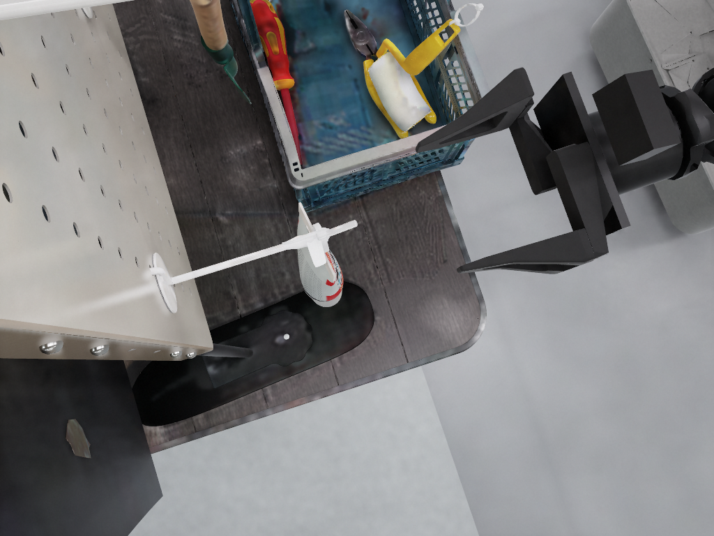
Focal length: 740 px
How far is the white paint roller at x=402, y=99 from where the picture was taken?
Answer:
78.3cm.
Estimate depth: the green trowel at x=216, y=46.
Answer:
52.6cm.
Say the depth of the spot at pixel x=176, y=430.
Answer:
77.7cm.
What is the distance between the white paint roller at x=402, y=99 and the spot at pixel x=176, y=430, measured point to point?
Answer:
42.5cm.
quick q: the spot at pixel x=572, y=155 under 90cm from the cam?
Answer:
Yes.
